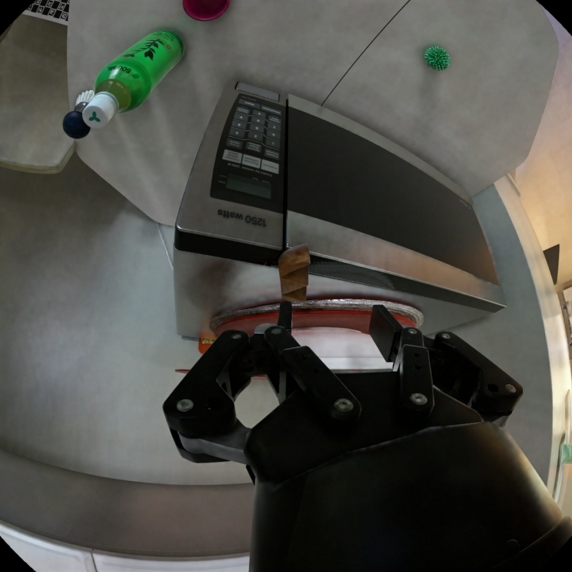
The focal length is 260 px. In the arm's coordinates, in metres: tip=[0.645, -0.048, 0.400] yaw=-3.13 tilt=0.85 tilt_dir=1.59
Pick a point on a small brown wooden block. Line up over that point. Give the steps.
Small brown wooden block: pixel (294, 275)
Going straight down, the gripper lands at: (308, 77)
Error right in the image ≈ -0.023 m
Error up in the image ≈ -0.025 m
Image right, in the arm's axes = (cos(yaw), sin(yaw)) = (cos(-3.13), sin(-3.13)) = (-1.000, -0.012)
Image up, in the arm's axes = (-sin(yaw), cos(yaw)) = (0.012, -1.000)
Move = error right × image right + error up × image up = -0.023 × (-1.000, -0.012) + (-0.025) × (0.012, -1.000) = (0.023, 0.025) m
Target = tip + move = (0.645, -0.048) + (0.023, 0.025) = (0.668, -0.023) m
Length of the move = √(0.023² + 0.025²) = 0.034 m
Lined up before moving (within 0.02 m)? 0.034 ≥ 0.02, so no
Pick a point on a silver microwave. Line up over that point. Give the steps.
Silver microwave: pixel (314, 188)
Going straight down, the gripper lands at: (308, 77)
Error right in the image ≈ -0.002 m
Error up in the image ≈ -0.029 m
Image right, in the arm's axes = (cos(yaw), sin(yaw)) = (cos(-3.13), sin(-3.13)) = (-1.000, -0.012)
Image up, in the arm's axes = (-sin(yaw), cos(yaw)) = (0.012, -1.000)
Move = error right × image right + error up × image up = -0.002 × (-1.000, -0.012) + (-0.029) × (0.012, -1.000) = (0.002, 0.029) m
Target = tip + move = (0.645, -0.048) + (0.002, 0.029) = (0.647, -0.019) m
Length of the move = √(0.002² + 0.029²) = 0.029 m
Lined up before moving (within 0.02 m)? 0.029 ≥ 0.02, so no
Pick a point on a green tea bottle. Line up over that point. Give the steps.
Green tea bottle: pixel (114, 81)
Going straight down, the gripper lands at: (308, 77)
Error right in the image ≈ -0.201 m
Error up in the image ≈ 0.092 m
Image right, in the arm's axes = (cos(yaw), sin(yaw)) = (cos(-3.13), sin(-3.13)) = (-1.000, -0.012)
Image up, in the arm's axes = (-sin(yaw), cos(yaw)) = (0.012, -1.000)
Move = error right × image right + error up × image up = -0.201 × (-1.000, -0.012) + 0.092 × (0.012, -1.000) = (0.202, -0.090) m
Target = tip + move = (0.645, -0.048) + (0.202, -0.090) = (0.847, -0.138) m
Length of the move = √(0.202² + (-0.090)²) = 0.221 m
Lined up before moving (within 0.02 m)? 0.221 ≥ 0.02, so no
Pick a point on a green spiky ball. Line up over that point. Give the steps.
Green spiky ball: pixel (438, 59)
Going straight down, the gripper lands at: (308, 77)
Error right in the image ≈ 0.179 m
Error up in the image ≈ 0.083 m
Image right, in the arm's axes = (cos(yaw), sin(yaw)) = (cos(-3.13), sin(-3.13)) = (-1.000, -0.012)
Image up, in the arm's axes = (-sin(yaw), cos(yaw)) = (0.012, -1.000)
Move = error right × image right + error up × image up = 0.179 × (-1.000, -0.012) + 0.083 × (0.012, -1.000) = (-0.178, -0.085) m
Target = tip + move = (0.645, -0.048) + (-0.178, -0.085) = (0.467, -0.133) m
Length of the move = √((-0.178)² + (-0.085)²) = 0.197 m
Lined up before moving (within 0.02 m)? 0.197 ≥ 0.02, so no
